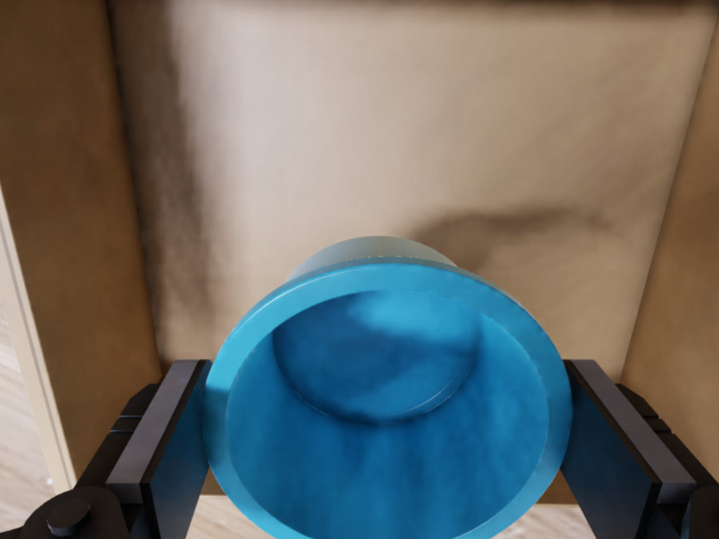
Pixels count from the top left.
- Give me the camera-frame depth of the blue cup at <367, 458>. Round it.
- ~14 cm.
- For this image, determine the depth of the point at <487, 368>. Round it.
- ~13 cm.
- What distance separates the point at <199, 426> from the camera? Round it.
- ~10 cm.
